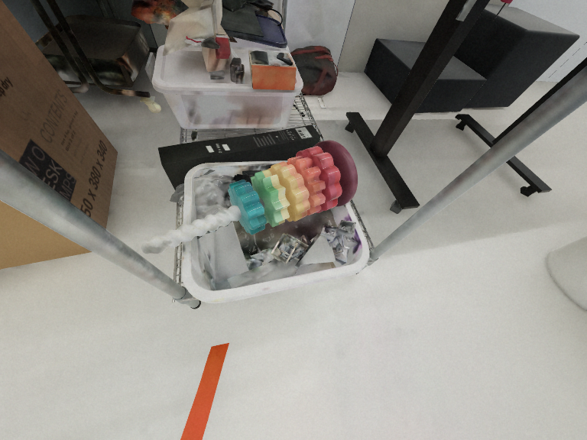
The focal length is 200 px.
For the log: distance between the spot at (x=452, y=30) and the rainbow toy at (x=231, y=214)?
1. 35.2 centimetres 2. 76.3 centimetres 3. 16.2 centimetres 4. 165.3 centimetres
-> 2
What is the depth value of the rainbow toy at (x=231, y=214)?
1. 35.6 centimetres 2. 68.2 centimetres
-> 1
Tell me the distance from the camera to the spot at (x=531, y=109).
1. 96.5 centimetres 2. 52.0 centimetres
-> 1
